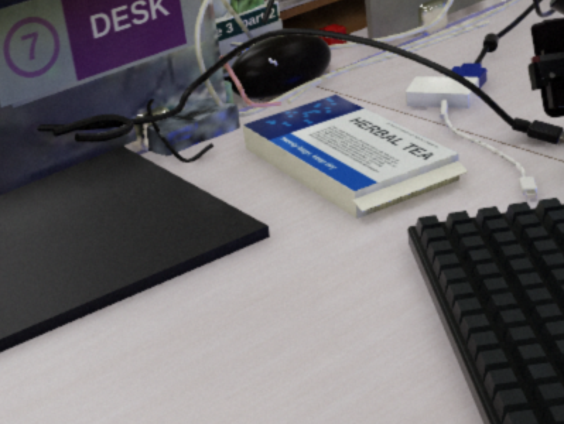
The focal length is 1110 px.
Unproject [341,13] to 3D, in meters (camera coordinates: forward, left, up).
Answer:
(1.307, -0.070, 0.234)

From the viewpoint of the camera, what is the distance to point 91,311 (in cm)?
77.8

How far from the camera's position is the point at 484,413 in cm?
61.8

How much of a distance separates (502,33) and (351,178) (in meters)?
0.376

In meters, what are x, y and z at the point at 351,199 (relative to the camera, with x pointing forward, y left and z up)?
(0.858, -0.053, 0.009)

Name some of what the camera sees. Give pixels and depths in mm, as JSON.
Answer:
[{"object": "white printed box", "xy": [361, 177], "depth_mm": 870}, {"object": "black cable", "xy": [556, 132], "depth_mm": 936}]

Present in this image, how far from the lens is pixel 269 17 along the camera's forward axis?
3.797 ft

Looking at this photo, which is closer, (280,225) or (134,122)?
(280,225)

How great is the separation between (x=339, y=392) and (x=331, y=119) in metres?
0.366

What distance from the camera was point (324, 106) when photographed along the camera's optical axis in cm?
101.0

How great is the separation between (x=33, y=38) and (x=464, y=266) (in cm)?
41.9

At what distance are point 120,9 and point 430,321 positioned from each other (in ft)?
1.390

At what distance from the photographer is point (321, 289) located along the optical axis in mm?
775

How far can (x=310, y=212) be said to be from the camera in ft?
2.887

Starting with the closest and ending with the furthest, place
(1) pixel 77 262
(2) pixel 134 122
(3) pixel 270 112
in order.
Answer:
(1) pixel 77 262 → (2) pixel 134 122 → (3) pixel 270 112

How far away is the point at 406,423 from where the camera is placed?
2.088 ft

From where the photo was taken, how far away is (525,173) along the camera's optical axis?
2.911ft

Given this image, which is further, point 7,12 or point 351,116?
point 351,116
